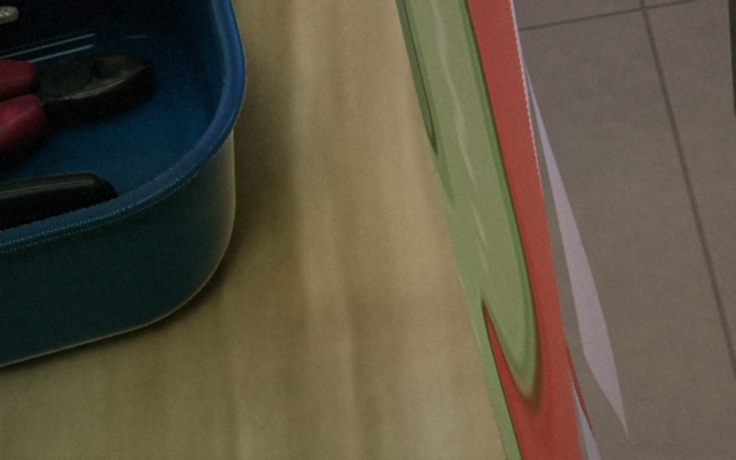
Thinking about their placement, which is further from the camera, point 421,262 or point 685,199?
point 685,199

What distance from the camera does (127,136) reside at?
626 mm

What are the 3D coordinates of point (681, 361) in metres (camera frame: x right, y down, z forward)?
(0.234, 0.098, 1.489)

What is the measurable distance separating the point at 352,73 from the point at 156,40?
0.220 ft

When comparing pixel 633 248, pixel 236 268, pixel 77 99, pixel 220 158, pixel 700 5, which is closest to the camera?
pixel 220 158

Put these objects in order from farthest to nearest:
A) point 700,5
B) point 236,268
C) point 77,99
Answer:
point 700,5, point 77,99, point 236,268

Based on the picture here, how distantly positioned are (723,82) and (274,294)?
3.855ft

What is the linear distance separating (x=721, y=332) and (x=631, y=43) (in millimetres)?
345

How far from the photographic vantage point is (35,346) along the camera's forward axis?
1.822ft

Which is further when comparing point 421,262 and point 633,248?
point 633,248

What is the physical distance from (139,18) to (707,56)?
3.700 feet

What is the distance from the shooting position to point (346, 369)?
0.548 meters

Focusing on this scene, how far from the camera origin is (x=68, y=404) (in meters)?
0.557

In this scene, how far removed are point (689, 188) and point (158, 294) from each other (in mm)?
1107

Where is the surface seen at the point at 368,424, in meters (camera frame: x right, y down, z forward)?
(0.000, 0.052, 0.533)

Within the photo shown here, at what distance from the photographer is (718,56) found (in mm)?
1714

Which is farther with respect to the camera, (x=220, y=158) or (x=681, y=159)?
(x=681, y=159)

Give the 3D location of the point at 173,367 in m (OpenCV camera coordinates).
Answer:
(-0.055, 0.039, 0.560)

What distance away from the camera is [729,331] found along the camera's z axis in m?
1.501

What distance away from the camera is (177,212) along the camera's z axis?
536 millimetres

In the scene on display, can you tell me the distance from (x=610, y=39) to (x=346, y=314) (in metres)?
1.226

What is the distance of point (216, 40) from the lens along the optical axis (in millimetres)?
569

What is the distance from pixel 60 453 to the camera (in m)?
0.545
